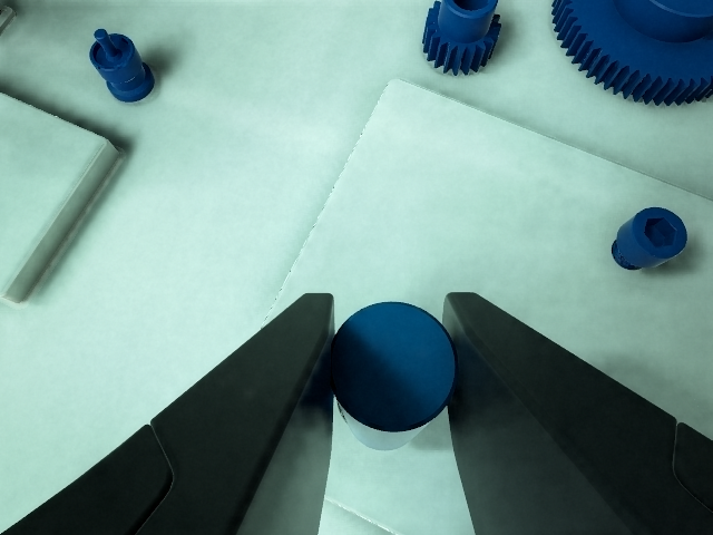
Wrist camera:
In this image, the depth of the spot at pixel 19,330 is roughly 13.9 centimetres.
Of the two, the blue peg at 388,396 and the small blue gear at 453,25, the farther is the small blue gear.
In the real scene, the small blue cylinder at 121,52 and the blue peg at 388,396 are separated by 13.5 centimetres, point to point.
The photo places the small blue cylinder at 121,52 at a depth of 14.9 centimetres.
